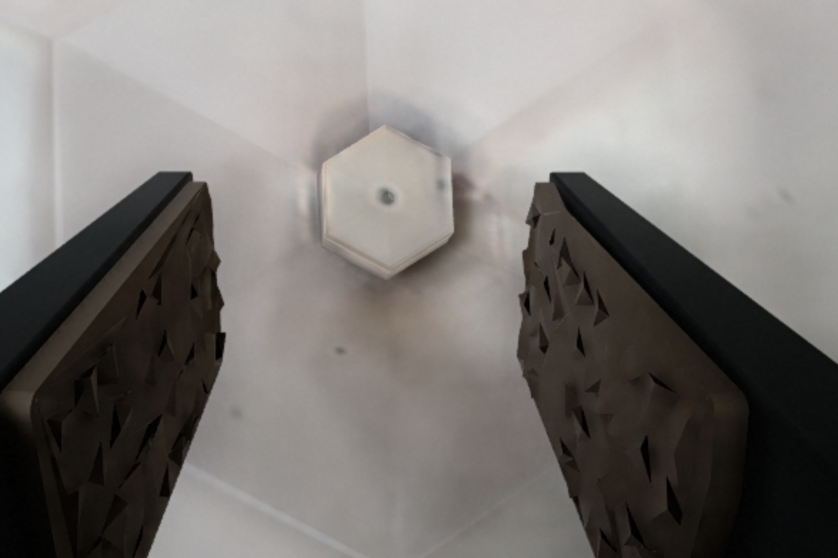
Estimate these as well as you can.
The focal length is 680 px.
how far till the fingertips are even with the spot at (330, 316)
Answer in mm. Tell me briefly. About 28 mm along the axis.
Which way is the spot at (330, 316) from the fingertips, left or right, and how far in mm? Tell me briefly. Looks like 7 mm left.
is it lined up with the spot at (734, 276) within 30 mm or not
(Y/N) N
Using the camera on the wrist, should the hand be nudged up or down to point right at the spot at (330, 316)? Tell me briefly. That's a move down.
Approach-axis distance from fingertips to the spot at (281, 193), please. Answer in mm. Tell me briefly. It's 38 mm.
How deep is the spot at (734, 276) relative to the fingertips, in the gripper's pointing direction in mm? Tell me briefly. The spot at (734, 276) is 26 mm ahead.
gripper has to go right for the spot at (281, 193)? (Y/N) N
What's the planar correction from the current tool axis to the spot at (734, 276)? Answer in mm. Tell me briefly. Go 61 mm right and 12 mm down.
